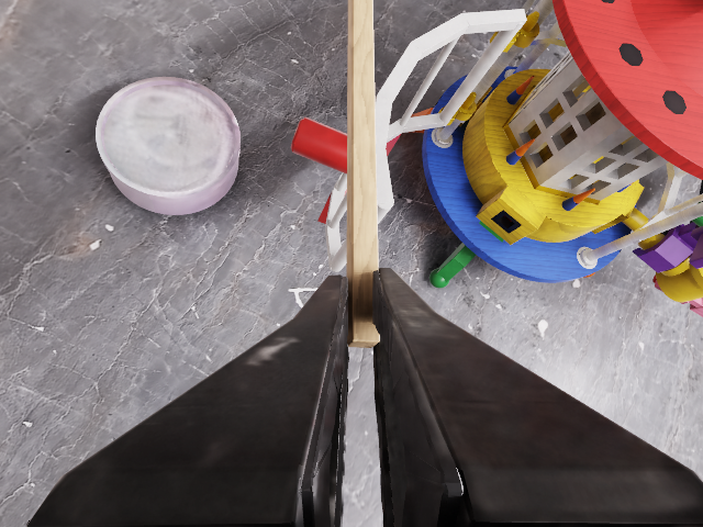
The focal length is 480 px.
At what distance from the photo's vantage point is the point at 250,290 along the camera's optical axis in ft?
1.049

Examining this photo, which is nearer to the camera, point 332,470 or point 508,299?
point 332,470

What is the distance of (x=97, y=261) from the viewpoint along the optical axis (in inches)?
11.87

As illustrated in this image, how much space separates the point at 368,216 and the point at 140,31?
1.098 ft

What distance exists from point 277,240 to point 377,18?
0.747ft

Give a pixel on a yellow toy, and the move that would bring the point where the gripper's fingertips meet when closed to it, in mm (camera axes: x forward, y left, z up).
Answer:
(493,167), offset (179, -85, 69)

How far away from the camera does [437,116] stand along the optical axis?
0.265 metres

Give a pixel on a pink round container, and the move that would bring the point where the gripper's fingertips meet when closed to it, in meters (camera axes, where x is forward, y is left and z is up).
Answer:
(171, 153), offset (0.187, 0.116, 0.079)

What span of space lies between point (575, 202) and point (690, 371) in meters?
0.217

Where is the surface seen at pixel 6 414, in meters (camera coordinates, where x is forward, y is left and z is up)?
(0.267, 0.194, -0.085)

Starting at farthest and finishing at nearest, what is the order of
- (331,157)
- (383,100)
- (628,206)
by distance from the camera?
(628,206) → (331,157) → (383,100)

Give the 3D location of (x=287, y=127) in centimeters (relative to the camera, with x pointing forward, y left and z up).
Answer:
(36.2, 4.9, 10.3)

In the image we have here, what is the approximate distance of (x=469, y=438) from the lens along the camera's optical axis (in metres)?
0.044

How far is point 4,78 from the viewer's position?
0.321m

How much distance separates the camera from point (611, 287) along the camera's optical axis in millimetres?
395

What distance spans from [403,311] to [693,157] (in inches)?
6.71

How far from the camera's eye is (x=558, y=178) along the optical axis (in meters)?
0.280

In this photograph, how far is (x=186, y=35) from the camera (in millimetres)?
364

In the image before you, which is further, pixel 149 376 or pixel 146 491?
pixel 149 376

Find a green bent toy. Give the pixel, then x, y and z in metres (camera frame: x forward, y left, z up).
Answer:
(453, 268), at (0.335, -0.072, -0.003)
